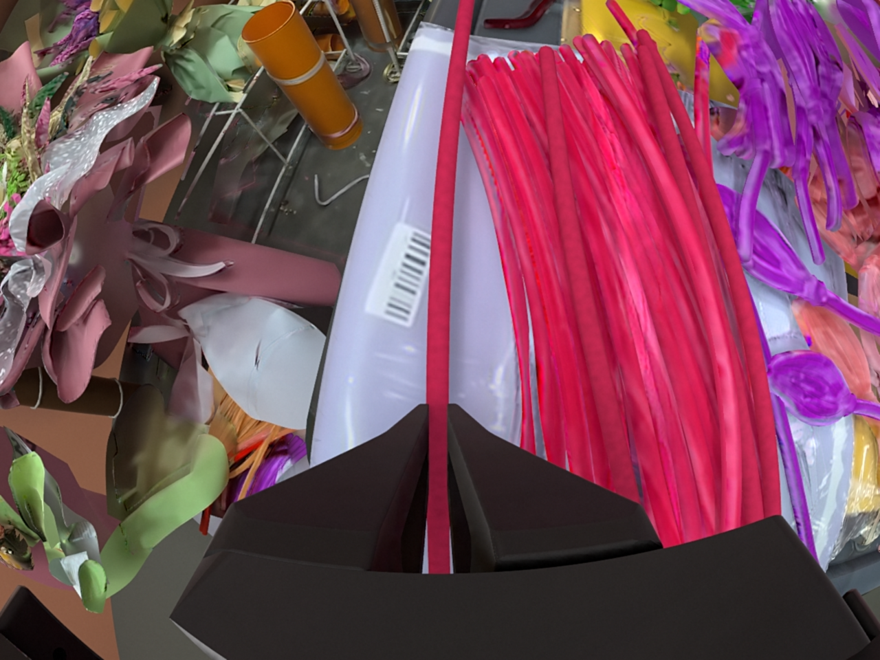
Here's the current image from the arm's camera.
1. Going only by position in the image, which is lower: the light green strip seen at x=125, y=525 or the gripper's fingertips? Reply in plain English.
In the image, the light green strip seen at x=125, y=525 appears lower than the gripper's fingertips.
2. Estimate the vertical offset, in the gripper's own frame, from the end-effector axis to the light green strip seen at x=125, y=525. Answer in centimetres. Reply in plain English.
The TCP, moving up or down in the gripper frame to center on the light green strip seen at x=125, y=525, needs to go 24.0cm down.
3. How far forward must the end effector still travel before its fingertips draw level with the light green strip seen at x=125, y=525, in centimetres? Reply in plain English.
To be level with the light green strip seen at x=125, y=525, the gripper must still advance 9.9cm.
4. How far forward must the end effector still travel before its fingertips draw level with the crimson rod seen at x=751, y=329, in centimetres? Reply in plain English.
To be level with the crimson rod seen at x=751, y=329, the gripper must still advance 0.7cm.
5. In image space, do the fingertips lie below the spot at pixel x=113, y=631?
No.
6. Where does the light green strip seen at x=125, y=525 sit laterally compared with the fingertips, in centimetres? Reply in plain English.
The lateral shift required before the jaws line up with the light green strip seen at x=125, y=525 is 34.6cm left.
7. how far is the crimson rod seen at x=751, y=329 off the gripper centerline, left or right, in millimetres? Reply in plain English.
To line the gripper up with the crimson rod seen at x=751, y=329, it needs to move 113mm right.
